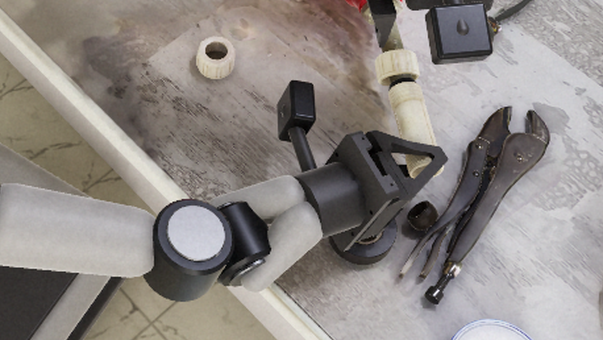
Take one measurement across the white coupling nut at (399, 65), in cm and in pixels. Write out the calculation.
Physical size ~ 4.0 cm
Edge pixels: (375, 70), (417, 62)
Apparent size = sqrt((417 - 375)**2 + (70 - 62)**2) = 43 px
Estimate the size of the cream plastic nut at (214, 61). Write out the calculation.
Physical size ~ 4.3 cm
Edge pixels: (212, 78), (219, 36)
Apparent size = sqrt((219 - 212)**2 + (78 - 36)**2) = 43 px
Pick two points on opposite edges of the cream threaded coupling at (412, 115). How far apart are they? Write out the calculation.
Physical size ~ 2.8 cm
Edge pixels: (396, 120), (426, 112)
Apparent size = sqrt((426 - 396)**2 + (120 - 112)**2) = 31 px
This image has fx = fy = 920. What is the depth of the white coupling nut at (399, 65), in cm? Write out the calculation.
Depth = focal length * physical size / apparent size = 920 * 4.0 / 43 = 85.6 cm
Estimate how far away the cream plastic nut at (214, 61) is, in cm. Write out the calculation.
Depth = focal length * physical size / apparent size = 920 * 4.3 / 43 = 92.0 cm
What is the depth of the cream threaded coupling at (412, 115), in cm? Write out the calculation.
Depth = focal length * physical size / apparent size = 920 * 2.8 / 31 = 83.1 cm
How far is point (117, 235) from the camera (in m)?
0.680
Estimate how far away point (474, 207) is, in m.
0.854
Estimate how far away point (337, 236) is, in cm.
80.2
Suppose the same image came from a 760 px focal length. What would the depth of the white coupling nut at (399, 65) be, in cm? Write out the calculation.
Depth = focal length * physical size / apparent size = 760 * 4.0 / 43 = 70.7 cm
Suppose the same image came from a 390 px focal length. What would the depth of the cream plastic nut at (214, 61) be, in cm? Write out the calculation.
Depth = focal length * physical size / apparent size = 390 * 4.3 / 43 = 39.0 cm
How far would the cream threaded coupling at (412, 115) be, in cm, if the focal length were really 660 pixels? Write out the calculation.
Depth = focal length * physical size / apparent size = 660 * 2.8 / 31 = 59.6 cm
